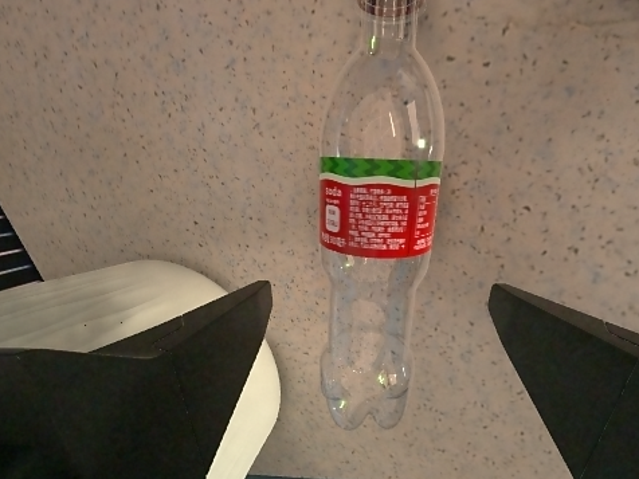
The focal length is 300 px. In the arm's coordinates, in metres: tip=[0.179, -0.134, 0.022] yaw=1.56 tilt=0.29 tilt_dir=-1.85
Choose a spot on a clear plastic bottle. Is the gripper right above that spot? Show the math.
Clear plastic bottle: at (373, 248)
Where the gripper would land: (396, 263)
Gap right in the image: about -0.010 m
Gap up in the image: about 0.008 m
Image right, in the arm's axes = (cos(yaw), sin(yaw)) = (cos(1.56), sin(1.56)) = (0.011, 1.000)
Image up, in the arm's axes = (-sin(yaw), cos(yaw)) = (-1.000, 0.011)
Move = gap right * image right + gap up * image up = -0.010 * (0.011, 1.000) + 0.008 * (-1.000, 0.011) = (-0.008, -0.010) m
New position = tip + move = (0.179, -0.134) + (-0.008, -0.010) = (0.171, -0.144) m
Distance to move = sqrt((-0.008)^2 + (-0.010)^2) = 0.013 m
Lined up (within 0.02 m)? 0.013 < 0.02, so yes
